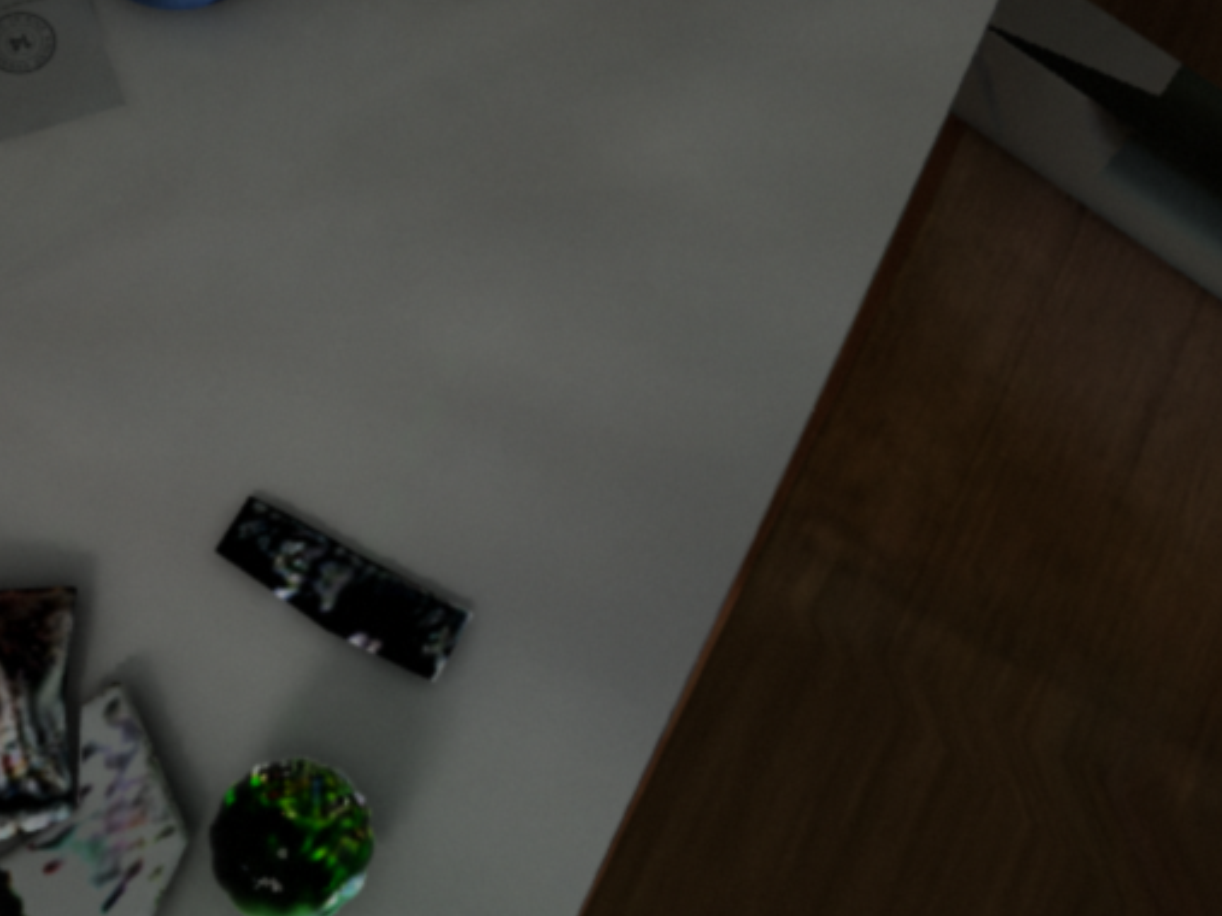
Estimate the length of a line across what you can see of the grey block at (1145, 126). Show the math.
Physical span: about 16.3 cm
Opposite edges: (1090, 209), (1185, 67)
Apparent span = sqrt((1185 - 1090)^2 + (209 - 67)^2) = 171 px
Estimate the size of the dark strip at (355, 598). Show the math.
Physical span: about 11.1 cm
Opposite edges: (229, 530), (452, 650)
Apparent span = sqrt((452 - 229)^2 + (650 - 530)^2) = 253 px
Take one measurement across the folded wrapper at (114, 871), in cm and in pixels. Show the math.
Physical span: about 5.7 cm
Opposite edges: (43, 829), (161, 899)
Apparent span = sqrt((161 - 43)^2 + (899 - 829)^2) = 137 px
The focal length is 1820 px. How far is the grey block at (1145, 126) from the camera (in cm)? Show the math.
Depth = focal length * physical span / apparent span = 1820 * 16.3 / 171 = 173.5 cm
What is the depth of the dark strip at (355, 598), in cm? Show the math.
Depth = focal length * physical span / apparent span = 1820 * 11.1 / 253 = 79.8 cm
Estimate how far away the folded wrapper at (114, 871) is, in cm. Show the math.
Depth = focal length * physical span / apparent span = 1820 * 5.7 / 137 = 75.7 cm
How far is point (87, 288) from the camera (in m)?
0.831
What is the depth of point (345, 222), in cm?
85.6
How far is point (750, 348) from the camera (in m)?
0.856
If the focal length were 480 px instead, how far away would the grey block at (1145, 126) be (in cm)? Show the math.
Depth = focal length * physical span / apparent span = 480 * 16.3 / 171 = 45.8 cm
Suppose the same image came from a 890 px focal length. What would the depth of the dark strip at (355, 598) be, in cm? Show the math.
Depth = focal length * physical span / apparent span = 890 * 11.1 / 253 = 39.0 cm
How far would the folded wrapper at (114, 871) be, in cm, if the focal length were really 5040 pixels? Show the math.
Depth = focal length * physical span / apparent span = 5040 * 5.7 / 137 = 209.7 cm
